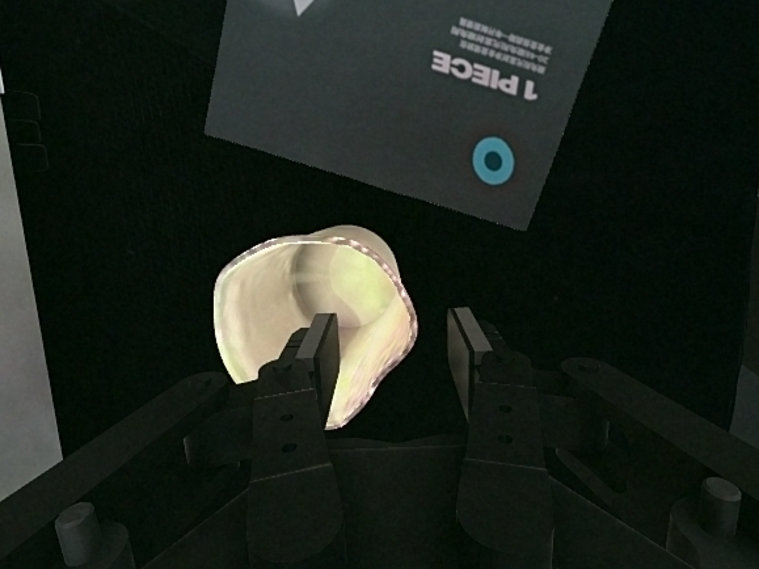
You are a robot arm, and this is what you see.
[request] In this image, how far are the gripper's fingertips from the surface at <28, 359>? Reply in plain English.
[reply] 174 millimeters away.
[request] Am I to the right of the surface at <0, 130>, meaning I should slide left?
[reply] yes
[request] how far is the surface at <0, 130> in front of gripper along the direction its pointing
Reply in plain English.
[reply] I'd say 52 millimeters.
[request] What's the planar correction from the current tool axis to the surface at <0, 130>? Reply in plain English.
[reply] It's 162 millimeters left and 72 millimeters up in the gripper's frame.
